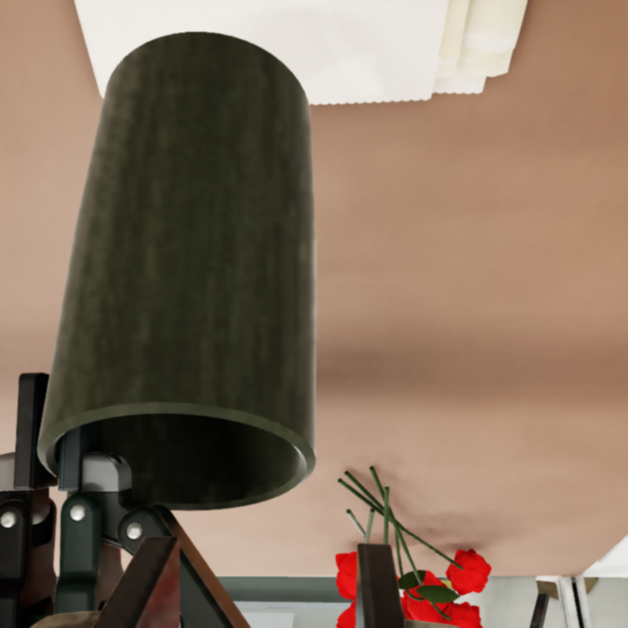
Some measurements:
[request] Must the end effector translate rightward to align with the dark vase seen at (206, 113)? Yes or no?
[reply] no
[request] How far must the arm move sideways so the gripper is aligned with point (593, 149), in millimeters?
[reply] Roughly 194 millimeters to the right for point (593, 149).
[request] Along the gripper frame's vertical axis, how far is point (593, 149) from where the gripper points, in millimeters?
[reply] Move 121 millimeters up.
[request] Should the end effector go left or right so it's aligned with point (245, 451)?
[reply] It's left for point (245, 451).
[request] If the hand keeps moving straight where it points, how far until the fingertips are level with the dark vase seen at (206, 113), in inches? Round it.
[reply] It's 5 inches.
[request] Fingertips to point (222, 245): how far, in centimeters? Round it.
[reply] About 12 centimeters straight-line.
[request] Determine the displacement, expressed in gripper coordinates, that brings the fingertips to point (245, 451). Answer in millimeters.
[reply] It's 20 millimeters to the left, 14 millimeters down and 128 millimeters forward in the gripper's frame.
